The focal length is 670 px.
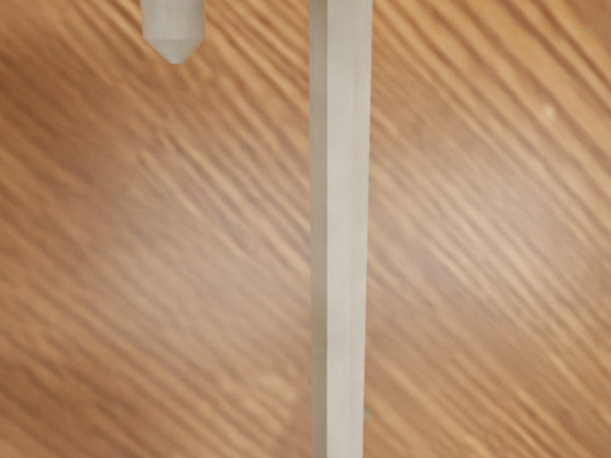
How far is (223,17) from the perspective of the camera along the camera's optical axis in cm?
15.4

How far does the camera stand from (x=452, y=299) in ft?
0.547

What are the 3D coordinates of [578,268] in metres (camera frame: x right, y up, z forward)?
(0.071, -0.010, 0.173)

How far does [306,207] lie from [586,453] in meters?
0.101

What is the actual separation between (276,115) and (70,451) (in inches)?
3.52

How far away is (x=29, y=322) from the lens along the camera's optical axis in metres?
0.149

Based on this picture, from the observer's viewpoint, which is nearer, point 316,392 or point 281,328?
point 316,392

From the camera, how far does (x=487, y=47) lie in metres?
0.166

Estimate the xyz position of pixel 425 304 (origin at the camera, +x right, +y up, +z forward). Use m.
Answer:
(0.030, -0.019, 0.166)

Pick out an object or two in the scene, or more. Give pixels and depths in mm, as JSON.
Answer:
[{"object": "cane", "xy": [335, 56], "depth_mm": 63}]

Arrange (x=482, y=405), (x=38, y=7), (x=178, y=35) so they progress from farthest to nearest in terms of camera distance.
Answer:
(x=482, y=405) > (x=38, y=7) > (x=178, y=35)

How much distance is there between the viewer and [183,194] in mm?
154

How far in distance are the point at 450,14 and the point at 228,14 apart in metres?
0.054

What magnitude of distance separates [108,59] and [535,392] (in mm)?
133

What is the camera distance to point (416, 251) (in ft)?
0.540

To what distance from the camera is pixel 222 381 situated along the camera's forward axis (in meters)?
0.157

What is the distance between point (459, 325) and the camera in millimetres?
167

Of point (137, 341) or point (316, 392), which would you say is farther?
point (137, 341)
